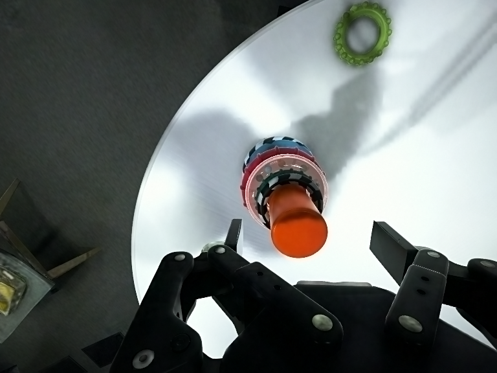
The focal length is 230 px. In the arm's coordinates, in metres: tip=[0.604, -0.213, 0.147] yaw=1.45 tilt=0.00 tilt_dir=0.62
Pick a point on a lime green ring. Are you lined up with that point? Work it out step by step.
Lime green ring: at (383, 26)
Going straight down, the gripper lands at: (281, 171)
Gap right in the picture ~ 0.116 m
Gap up in the picture ~ 0.176 m
Picture right, in the arm's axes = (cos(yaw), sin(yaw)) = (cos(1.45), sin(1.45)) = (0.121, 0.993)
Picture up, in the arm's axes = (-sin(yaw), cos(yaw)) = (-0.993, 0.121)
Move = gap right * picture right + gap up * picture up = 0.116 * (0.121, 0.993) + 0.176 * (-0.993, 0.121) = (-0.161, 0.136) m
New position = tip + move = (0.604, -0.213) + (-0.161, 0.136) = (0.443, -0.077) m
Length of the move = sqrt((-0.161)**2 + 0.136**2) = 0.211 m
Lined up (within 0.02 m)? 0.211 >= 0.02, so no
